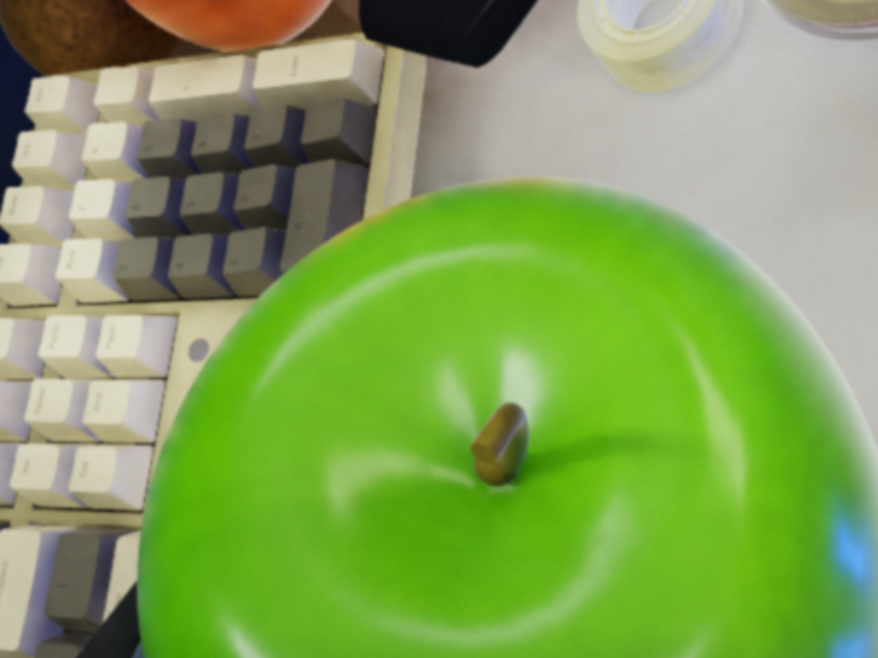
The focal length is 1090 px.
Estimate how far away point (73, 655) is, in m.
0.28
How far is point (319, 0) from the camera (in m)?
0.33
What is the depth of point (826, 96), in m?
0.29
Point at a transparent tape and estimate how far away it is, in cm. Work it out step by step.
Position in the image: (681, 54)
Endpoints: (577, 19), (740, 19)
Size in the image = 740 − 577 = 163 px
Actual size ≈ 4.7 cm
Distance from the camera = focal length × actual size / size in the image = 1090 × 4.7 / 163 = 31.4 cm
